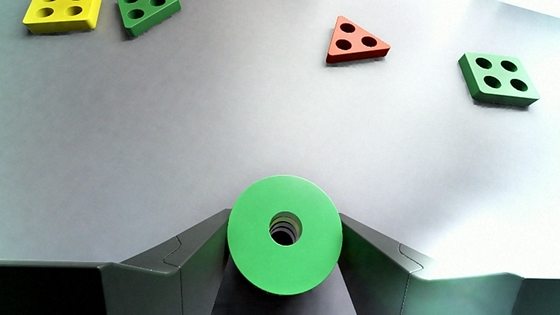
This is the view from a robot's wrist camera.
The distance between the camera and the green square near 489,81 comes out to 177 millimeters.
Relative to the camera, the green ring near 317,251 sits at a depth of 86 millimeters.
From the viewpoint, the surface at 302,15 is farther than the surface at 520,218 by approximately 75 millimeters.
The depth of the surface at 535,241 is 127 millimeters.
Looking through the camera, the red triangle near 356,32 is about 187 millimeters away.
